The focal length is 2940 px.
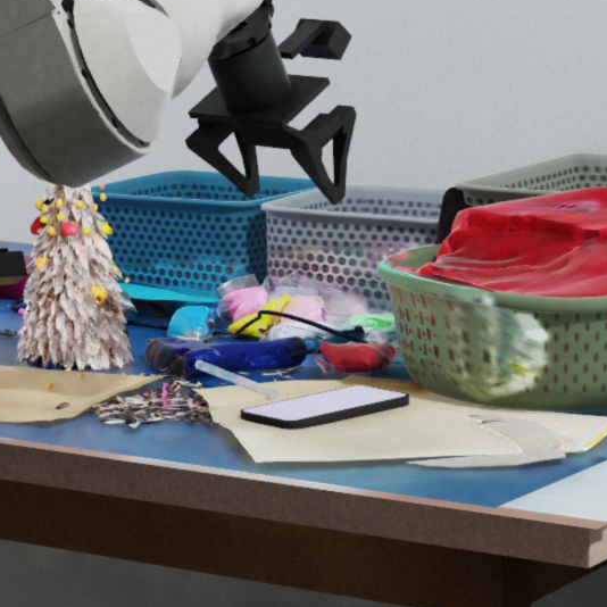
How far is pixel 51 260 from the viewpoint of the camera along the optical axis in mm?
2682

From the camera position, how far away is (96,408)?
2.497 m

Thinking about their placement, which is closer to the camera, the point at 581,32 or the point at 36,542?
the point at 36,542

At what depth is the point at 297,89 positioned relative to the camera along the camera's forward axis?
93.58 inches

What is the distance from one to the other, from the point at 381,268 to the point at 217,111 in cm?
23.4

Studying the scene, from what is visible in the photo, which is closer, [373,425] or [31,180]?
[373,425]

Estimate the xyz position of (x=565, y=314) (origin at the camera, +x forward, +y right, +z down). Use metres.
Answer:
(2.416, 0.216, 0.009)

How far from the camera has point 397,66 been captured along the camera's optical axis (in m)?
3.147

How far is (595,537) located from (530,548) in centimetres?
5.1

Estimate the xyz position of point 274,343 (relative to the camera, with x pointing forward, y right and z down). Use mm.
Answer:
(2653, -26, 36)

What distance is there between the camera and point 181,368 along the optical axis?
262.1 centimetres

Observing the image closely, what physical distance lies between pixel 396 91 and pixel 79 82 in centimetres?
131.8

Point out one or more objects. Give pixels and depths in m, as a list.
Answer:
- cone-shaped tree decoration (59, 306): 2.674 m
- blue glue gun (246, 354): 2.646 m
- green plastic basket (547, 330): 2.423 m
- phone (341, 406): 2.439 m
- tan paper sheet (2, 389): 2.581 m

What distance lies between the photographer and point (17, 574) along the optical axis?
354.5cm

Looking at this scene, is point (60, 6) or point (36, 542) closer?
point (60, 6)

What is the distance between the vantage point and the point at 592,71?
3.021 metres

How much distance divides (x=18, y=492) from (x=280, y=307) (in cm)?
41.7

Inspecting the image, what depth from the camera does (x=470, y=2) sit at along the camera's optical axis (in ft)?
10.128
